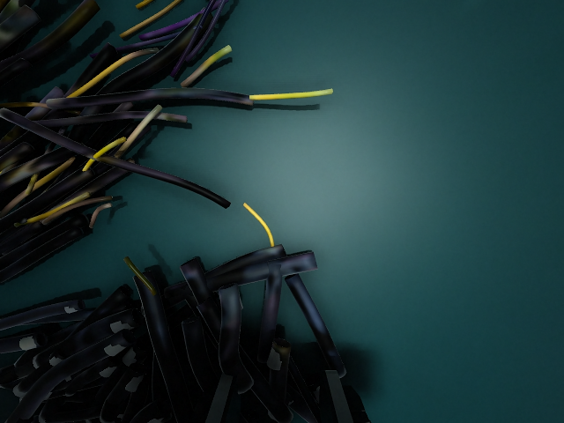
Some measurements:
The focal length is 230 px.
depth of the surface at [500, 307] I'd say 11.5 centimeters.
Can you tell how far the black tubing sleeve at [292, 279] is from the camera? Its depth is about 10.8 centimeters.
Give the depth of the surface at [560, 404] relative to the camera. Around 12.2 centimeters.
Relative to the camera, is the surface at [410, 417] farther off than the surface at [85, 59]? yes
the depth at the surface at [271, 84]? 10.1 centimeters or so.
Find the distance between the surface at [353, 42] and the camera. Maybe 9.8 centimeters.
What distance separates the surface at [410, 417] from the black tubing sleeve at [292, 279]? 10.3 centimeters or so.
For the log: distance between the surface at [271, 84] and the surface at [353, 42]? Somewhere around 3.9 centimeters.
